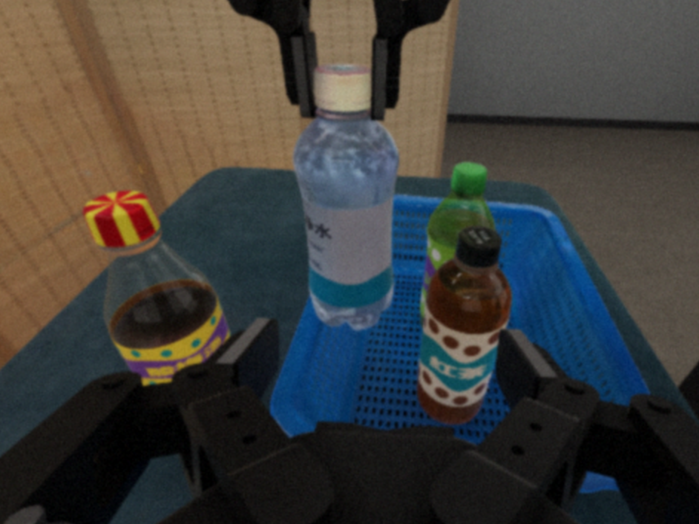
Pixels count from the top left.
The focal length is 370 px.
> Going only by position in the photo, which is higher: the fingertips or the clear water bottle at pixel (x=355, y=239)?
In the photo, the clear water bottle at pixel (x=355, y=239) appears higher than the fingertips.
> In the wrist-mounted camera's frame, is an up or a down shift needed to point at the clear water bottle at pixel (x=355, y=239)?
Looks like up.
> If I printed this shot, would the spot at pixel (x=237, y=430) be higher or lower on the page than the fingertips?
In the shot, the spot at pixel (x=237, y=430) appears lower than the fingertips.
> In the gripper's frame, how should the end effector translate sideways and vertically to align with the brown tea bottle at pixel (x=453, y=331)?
It's 1.8 inches to the right and 1.8 inches down.
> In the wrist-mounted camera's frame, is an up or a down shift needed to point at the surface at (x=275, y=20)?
Looks like up.
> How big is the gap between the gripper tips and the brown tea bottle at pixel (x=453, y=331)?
Distance is 5.1 inches.
